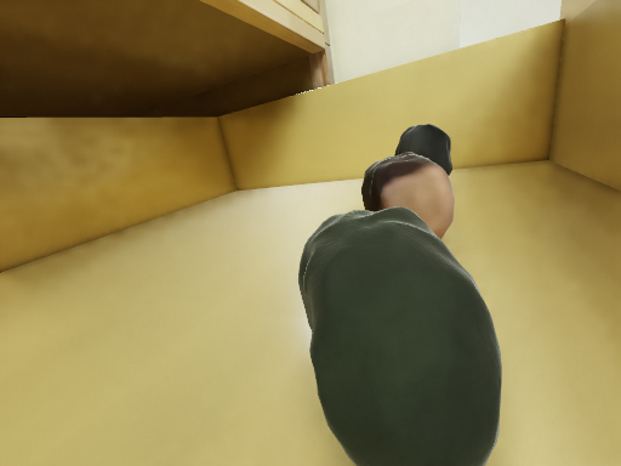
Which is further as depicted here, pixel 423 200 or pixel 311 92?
pixel 311 92

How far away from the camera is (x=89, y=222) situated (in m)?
0.32

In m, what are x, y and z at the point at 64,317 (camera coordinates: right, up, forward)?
(-0.134, -0.046, 0.144)

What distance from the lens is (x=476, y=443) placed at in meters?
0.04

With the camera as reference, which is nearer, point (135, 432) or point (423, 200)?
point (135, 432)

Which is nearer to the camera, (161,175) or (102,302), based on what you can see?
(102,302)

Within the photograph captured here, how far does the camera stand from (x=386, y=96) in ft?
1.18

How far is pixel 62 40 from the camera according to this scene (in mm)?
243

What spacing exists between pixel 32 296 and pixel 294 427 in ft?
0.72

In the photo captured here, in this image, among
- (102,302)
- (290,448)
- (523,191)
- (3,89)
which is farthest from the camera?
(3,89)

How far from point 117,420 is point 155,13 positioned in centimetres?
29.5

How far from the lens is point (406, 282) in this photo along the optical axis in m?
0.04

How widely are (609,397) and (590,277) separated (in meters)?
0.06

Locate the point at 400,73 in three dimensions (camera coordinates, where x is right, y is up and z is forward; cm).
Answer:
(11.7, 20.7, 34.3)

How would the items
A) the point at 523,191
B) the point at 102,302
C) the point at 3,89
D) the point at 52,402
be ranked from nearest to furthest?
the point at 52,402 < the point at 102,302 < the point at 523,191 < the point at 3,89

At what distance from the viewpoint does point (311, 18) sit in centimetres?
34.8

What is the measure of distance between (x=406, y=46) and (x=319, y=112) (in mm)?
148

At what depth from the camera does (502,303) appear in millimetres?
96

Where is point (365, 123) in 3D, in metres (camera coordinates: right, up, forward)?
(0.080, 0.159, 0.383)

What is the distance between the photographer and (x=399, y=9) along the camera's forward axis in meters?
0.36

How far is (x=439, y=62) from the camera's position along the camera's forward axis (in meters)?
0.32

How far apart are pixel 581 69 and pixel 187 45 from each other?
391 mm

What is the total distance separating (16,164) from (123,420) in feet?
1.07
